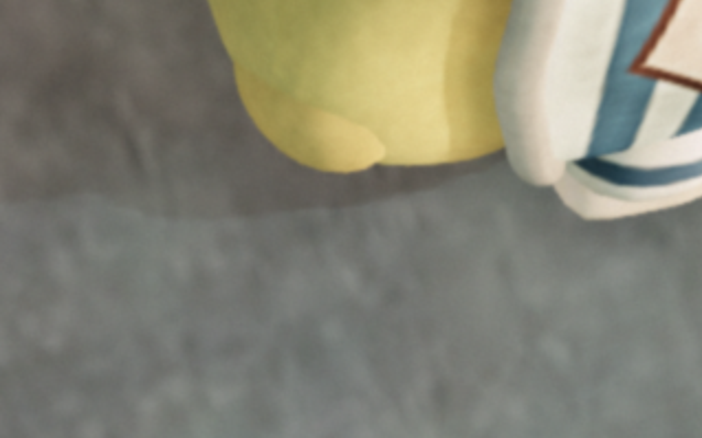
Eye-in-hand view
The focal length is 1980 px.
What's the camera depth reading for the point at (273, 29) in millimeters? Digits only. 295
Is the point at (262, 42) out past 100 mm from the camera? Yes
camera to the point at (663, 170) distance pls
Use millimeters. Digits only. 349
